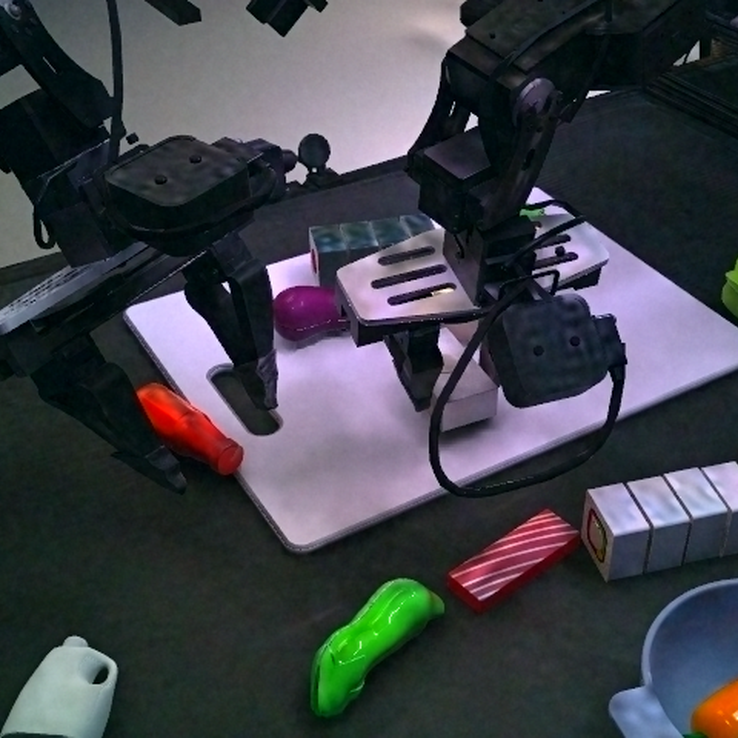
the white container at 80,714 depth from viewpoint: 533 millimeters
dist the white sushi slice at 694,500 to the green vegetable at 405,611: 172 millimeters
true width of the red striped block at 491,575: 28 millimeters
